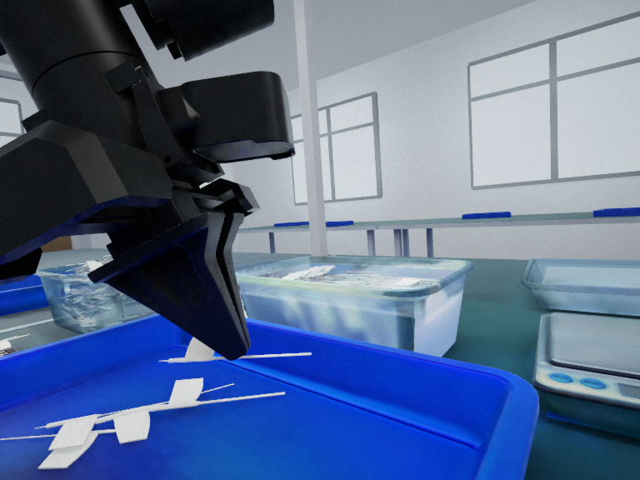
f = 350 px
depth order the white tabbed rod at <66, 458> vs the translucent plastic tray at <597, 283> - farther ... The translucent plastic tray
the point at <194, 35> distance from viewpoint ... 0.178 m
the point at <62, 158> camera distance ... 0.087 m
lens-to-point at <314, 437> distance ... 0.175 m
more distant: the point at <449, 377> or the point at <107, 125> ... The point at <449, 377>
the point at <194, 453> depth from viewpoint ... 0.169 m
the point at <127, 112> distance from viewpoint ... 0.155 m
